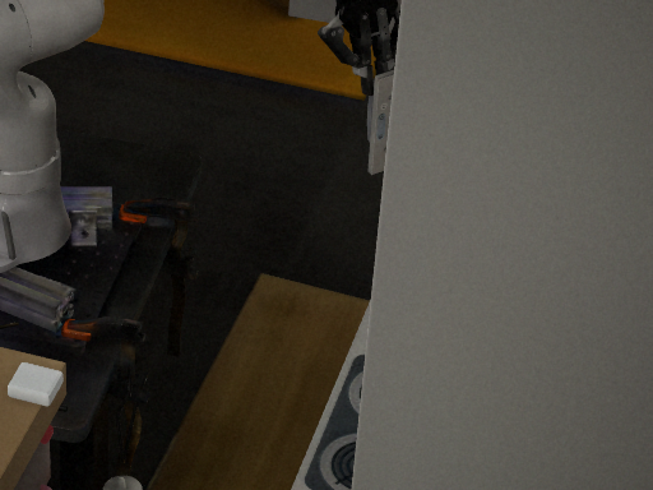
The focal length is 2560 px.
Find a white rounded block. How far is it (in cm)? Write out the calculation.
Pixel: (33, 378)
Endpoints: (12, 378), (58, 389)
Size in the image = √((58 - 12)² + (389 - 378)²) = 47 px
True size ≈ 4.6 cm
Depth = focal length · true size / size in the image = 2560 · 4.6 / 47 = 250.6 cm
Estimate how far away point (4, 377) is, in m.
2.50
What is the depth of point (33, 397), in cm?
246.3
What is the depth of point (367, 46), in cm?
314.1
